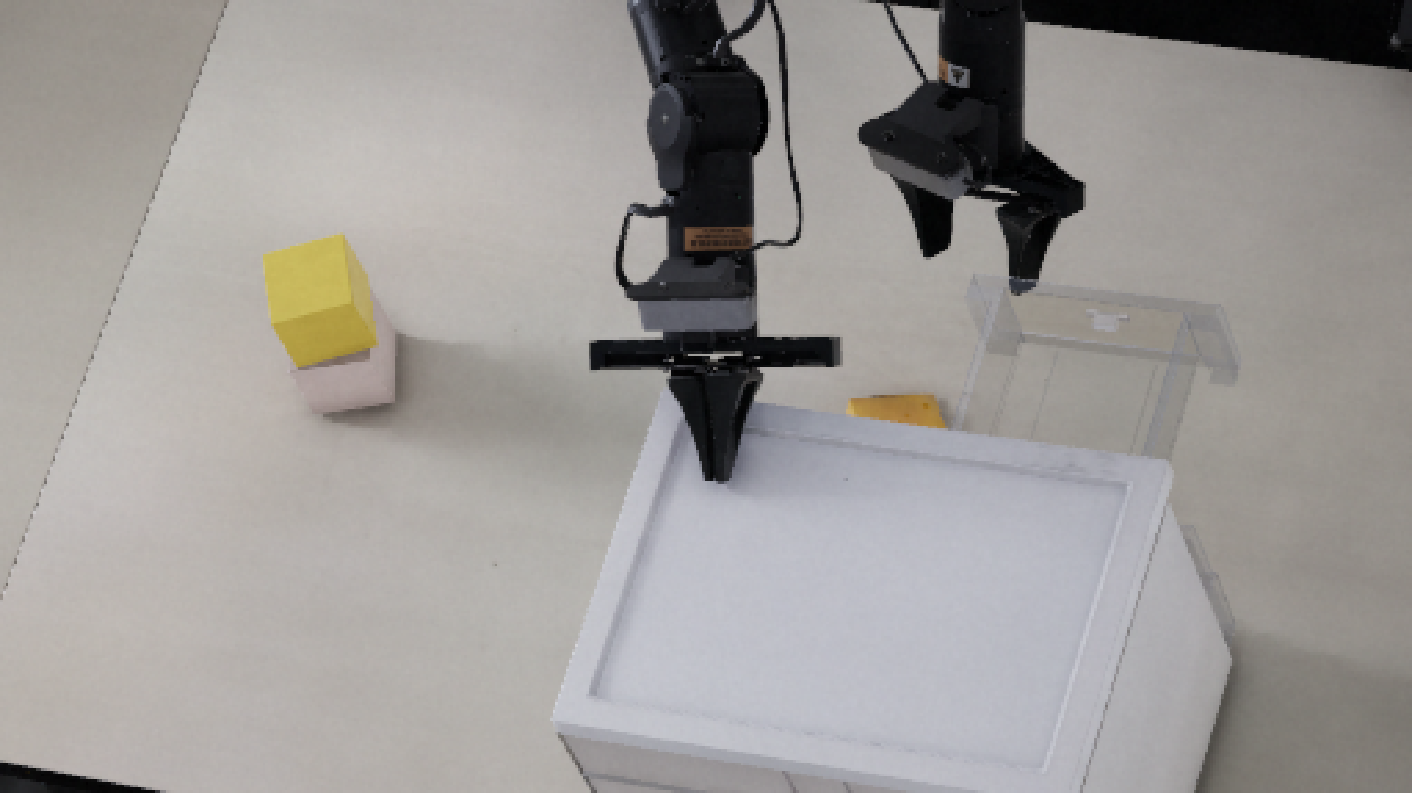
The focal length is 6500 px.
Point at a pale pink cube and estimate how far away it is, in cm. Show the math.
Location: (360, 382)
Endpoints: (302, 394), (395, 339)
Span in the image = sqrt((395 - 302)**2 + (394 - 339)**2) = 108 px
Real span ~ 8.0 cm
Distance = focal length * real span / span in the image = 6500 * 8.0 / 108 = 481.5 cm
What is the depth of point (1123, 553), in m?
4.071
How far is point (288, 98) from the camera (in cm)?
473.2
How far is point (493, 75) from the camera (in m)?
4.691
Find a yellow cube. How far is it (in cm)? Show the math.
Location: (335, 285)
Endpoints: (304, 243), (334, 355)
Span in the image = sqrt((334 - 304)**2 + (355 - 243)**2) = 116 px
Real span ~ 8.1 cm
Distance = focal length * real span / span in the image = 6500 * 8.1 / 116 = 453.9 cm
